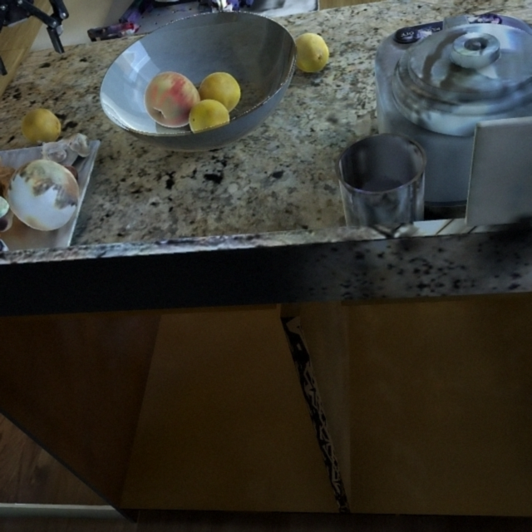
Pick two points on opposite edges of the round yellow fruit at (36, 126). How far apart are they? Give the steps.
Physical size: about 6.1 cm
Edge pixels: (21, 130), (59, 122)
Size in the image = sqrt((59 - 21)^2 + (130 - 122)^2) = 39 px
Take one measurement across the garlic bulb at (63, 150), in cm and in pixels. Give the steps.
Physical size: about 7.1 cm
Edge pixels: (42, 154), (90, 146)
Size in the image = sqrt((90 - 42)^2 + (154 - 146)^2) = 49 px
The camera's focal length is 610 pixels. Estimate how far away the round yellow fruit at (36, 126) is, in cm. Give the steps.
Distance from the camera = focal length * physical size / size in the image = 610 * 6.1 / 39 = 95.4 cm
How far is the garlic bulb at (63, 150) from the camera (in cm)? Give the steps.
Distance from the camera = focal length * physical size / size in the image = 610 * 7.1 / 49 = 88.4 cm
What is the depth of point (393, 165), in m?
0.685
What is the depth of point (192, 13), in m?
1.377
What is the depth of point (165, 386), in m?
1.604
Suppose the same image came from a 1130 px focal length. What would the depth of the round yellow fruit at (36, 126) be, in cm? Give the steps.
Distance from the camera = focal length * physical size / size in the image = 1130 * 6.1 / 39 = 176.7 cm
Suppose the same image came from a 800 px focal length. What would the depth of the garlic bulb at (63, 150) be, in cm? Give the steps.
Distance from the camera = focal length * physical size / size in the image = 800 * 7.1 / 49 = 115.9 cm
